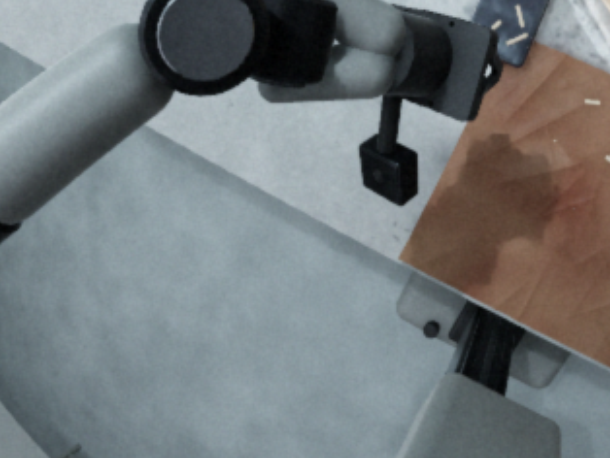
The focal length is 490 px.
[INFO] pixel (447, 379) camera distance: 523 mm
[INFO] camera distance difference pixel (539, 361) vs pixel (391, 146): 756 mm
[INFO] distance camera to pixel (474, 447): 417 mm
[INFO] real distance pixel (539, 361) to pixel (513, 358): 67 mm
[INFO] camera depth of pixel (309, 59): 257 mm
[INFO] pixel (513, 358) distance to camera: 1119 mm
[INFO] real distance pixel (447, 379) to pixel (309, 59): 410 mm
